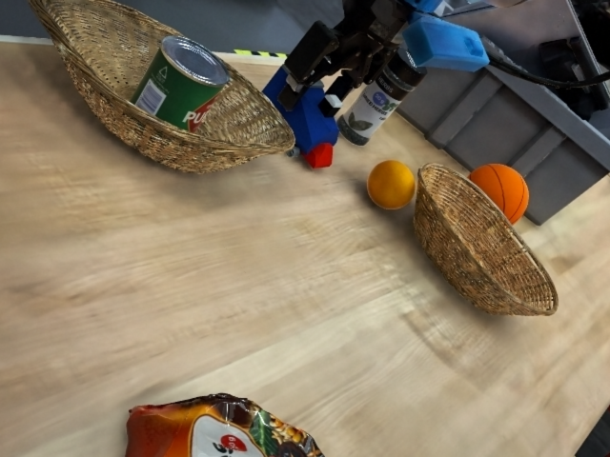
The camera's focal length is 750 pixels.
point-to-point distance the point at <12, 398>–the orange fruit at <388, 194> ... 499 millimeters
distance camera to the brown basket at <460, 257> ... 803 millimeters
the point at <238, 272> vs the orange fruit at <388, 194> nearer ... the point at <238, 272>
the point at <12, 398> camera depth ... 434 millimeters
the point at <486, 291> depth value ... 803 millimeters
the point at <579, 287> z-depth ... 1076 millimeters
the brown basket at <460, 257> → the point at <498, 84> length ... 337 millimeters
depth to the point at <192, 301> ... 577 millimeters
